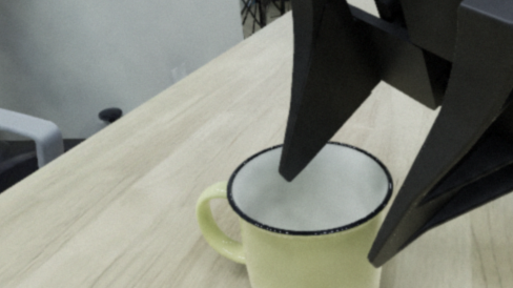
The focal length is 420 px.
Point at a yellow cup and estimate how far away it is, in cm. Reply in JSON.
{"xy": [296, 240], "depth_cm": 21.3}
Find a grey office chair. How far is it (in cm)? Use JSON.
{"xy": [16, 123], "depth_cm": 67.0}
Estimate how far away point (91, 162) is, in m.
0.45
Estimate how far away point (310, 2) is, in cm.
18.4
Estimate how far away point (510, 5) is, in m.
0.11
